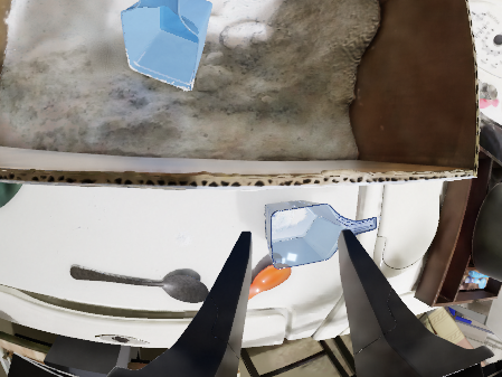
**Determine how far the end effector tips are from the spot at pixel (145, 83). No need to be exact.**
18 cm.

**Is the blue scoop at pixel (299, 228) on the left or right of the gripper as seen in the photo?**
Right.

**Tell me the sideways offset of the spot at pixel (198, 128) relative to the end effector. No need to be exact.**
7 cm to the left.

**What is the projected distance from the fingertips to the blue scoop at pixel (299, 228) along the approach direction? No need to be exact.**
14 cm.

